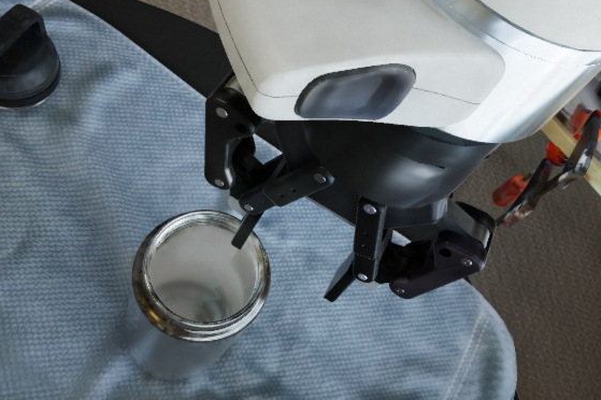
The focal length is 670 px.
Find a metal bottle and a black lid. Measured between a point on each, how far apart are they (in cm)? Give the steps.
Metal bottle: at (189, 315), depth ≈ 57.4 cm
Black lid: at (9, 47), depth ≈ 58.3 cm
Gap across the image ≈ 28.0 cm
Depth gap = 58.3 − 57.4 = 0.9 cm
Straight-line distance = √(gap across the image² + depth gap²) = √(28.0² + 0.9²) = 28.0 cm
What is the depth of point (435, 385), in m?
0.652
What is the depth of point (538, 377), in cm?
154.4
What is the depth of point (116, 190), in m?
0.609
